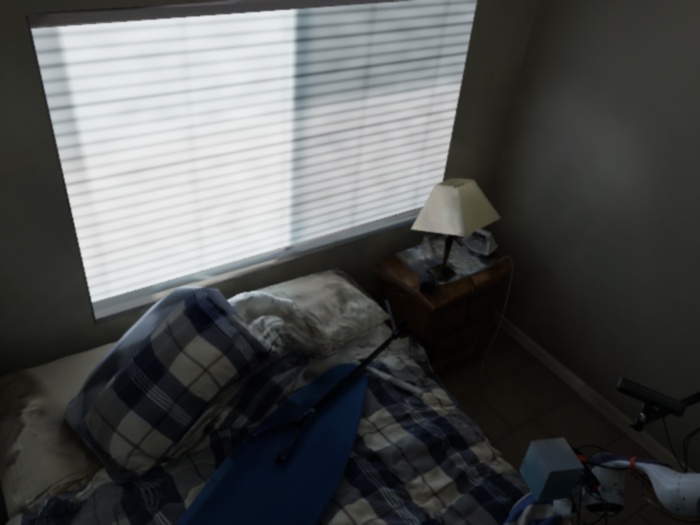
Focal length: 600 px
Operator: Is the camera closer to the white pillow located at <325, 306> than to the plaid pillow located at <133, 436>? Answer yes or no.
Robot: no
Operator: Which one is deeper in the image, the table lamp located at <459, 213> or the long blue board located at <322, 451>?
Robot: the table lamp
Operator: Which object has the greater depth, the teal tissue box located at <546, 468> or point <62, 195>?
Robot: point <62, 195>
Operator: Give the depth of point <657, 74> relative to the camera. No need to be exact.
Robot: approx. 2.5 m
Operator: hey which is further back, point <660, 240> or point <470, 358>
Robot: point <470, 358>
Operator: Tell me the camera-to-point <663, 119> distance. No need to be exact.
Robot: approx. 2.5 m
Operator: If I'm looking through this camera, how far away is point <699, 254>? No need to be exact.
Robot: approx. 2.5 m
